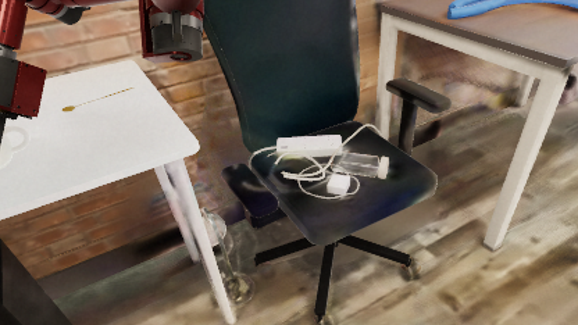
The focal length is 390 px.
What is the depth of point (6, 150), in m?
0.701
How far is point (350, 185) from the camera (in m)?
1.158
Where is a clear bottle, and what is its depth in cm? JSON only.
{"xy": [341, 160], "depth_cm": 116.9}
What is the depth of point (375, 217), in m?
1.101
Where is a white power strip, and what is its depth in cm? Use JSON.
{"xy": [329, 145], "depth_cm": 128.0}
